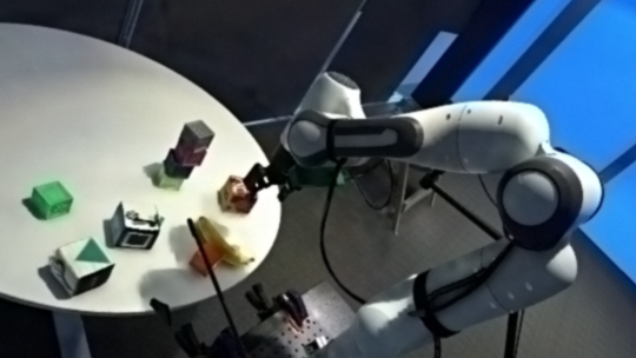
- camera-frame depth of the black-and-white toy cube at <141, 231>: 1016 mm
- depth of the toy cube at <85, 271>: 881 mm
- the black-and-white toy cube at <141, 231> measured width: 113 mm
